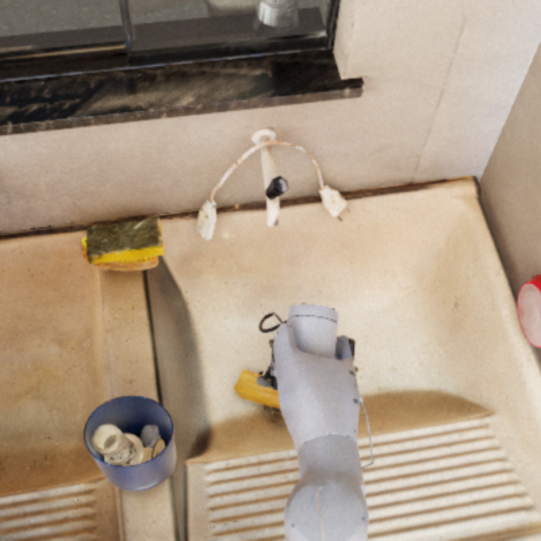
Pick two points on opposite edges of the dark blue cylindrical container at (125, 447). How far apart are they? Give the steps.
Physical size ≈ 10.8 cm
Edge pixels: (96, 462), (173, 423)
Size in pixels = √((173 − 96)² + (462 − 423)²) = 86 px
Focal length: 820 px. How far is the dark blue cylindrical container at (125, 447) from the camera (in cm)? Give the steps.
Distance = focal length × physical size ÷ size in pixels = 820 × 10.8 ÷ 86 = 103.0 cm
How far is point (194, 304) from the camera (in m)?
1.523
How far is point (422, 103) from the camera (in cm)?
123.8
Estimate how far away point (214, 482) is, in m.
1.255
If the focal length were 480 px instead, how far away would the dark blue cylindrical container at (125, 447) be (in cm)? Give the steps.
Distance = focal length × physical size ÷ size in pixels = 480 × 10.8 ÷ 86 = 60.3 cm
